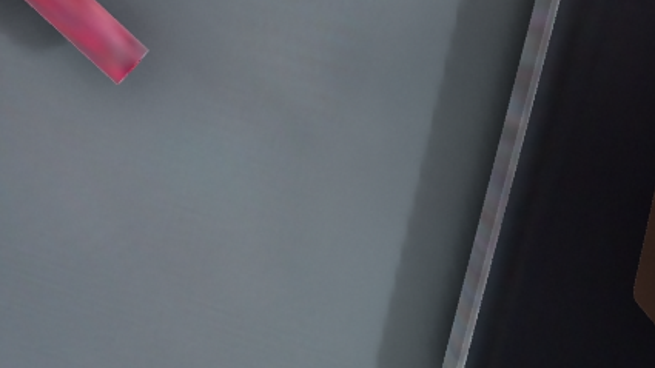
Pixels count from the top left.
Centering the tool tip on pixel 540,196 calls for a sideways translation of 2 in to the right.
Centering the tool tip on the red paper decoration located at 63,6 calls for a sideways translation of 1 in to the left.
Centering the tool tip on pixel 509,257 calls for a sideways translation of 2 in to the right.
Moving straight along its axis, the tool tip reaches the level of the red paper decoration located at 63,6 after 3 in.
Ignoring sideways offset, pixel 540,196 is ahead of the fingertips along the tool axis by 3 in.
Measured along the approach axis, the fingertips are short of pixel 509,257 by 3 in.
